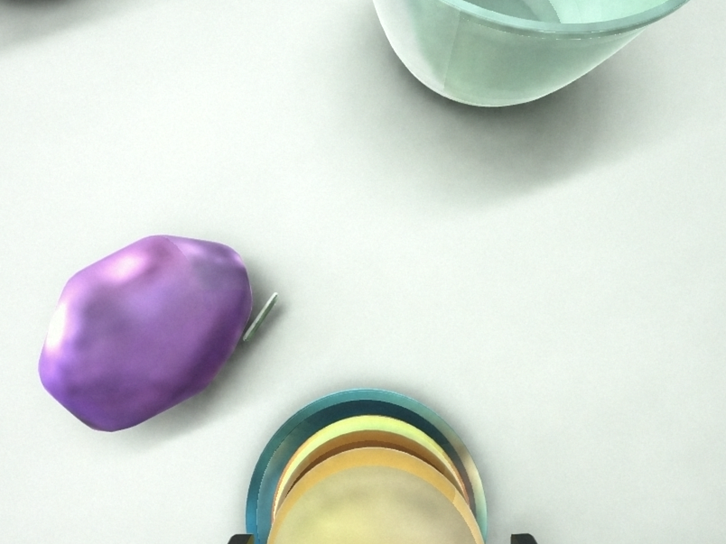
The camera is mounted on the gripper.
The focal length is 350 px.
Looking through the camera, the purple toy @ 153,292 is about 124mm away.
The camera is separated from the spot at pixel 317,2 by 221mm.
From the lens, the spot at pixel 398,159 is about 198mm away.
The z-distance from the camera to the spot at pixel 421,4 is 132mm.
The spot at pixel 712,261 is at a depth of 183mm.
